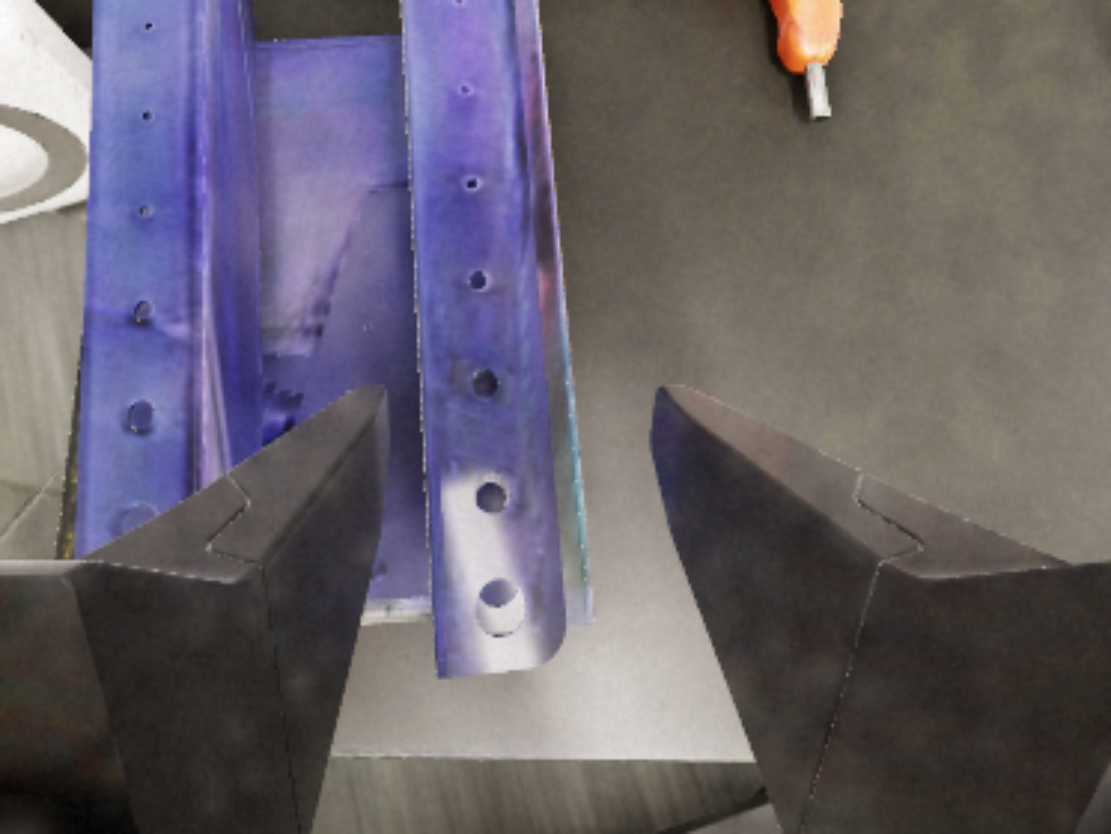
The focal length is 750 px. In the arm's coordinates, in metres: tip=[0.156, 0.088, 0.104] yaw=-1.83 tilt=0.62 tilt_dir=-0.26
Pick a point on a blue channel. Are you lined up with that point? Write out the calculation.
Blue channel: pixel (397, 209)
Where the gripper would land, going straight down: (505, 440)
Gap right in the image: about -0.030 m
Gap up in the image: about 0.080 m
Image right, in the arm's axes = (cos(yaw), sin(yaw)) = (cos(-1.83), sin(-1.83)) = (-0.256, -0.967)
Image up, in the arm's axes = (-sin(yaw), cos(yaw)) = (0.967, -0.256)
Move = gap right * image right + gap up * image up = -0.030 * (-0.256, -0.967) + 0.080 * (0.967, -0.256) = (0.085, 0.009) m
Goal = tip + move = (0.156, 0.088) + (0.085, 0.009) = (0.241, 0.097) m
Distance to move = sqrt(0.085^2 + 0.009^2) = 0.085 m
Lined up (within 0.02 m)? 0.085 >= 0.02, so no
